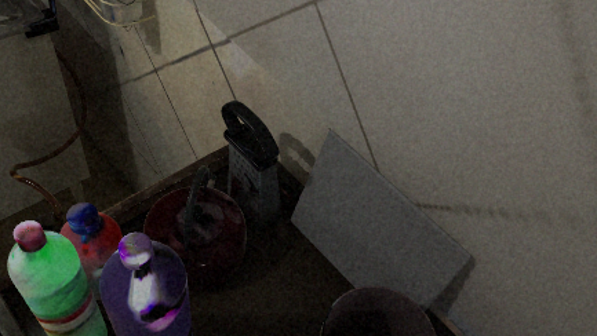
The box grater seen at (x=248, y=186) has a depth from the camera of ninety-two centimetres.
Measured from the camera, the surface at (x=168, y=210) is eighty-seven centimetres away.
The distance from the box grater seen at (x=248, y=186) to the purple bottle seen at (x=134, y=310) is thirty-eight centimetres.
The distance of the pale green bottle seen at (x=36, y=262) from the surface at (x=53, y=271) is about two centimetres.
The scene depth at the surface at (x=377, y=294) is seventy-eight centimetres.
The distance from the camera to the surface at (x=160, y=251) comes out to fifty-nine centimetres.
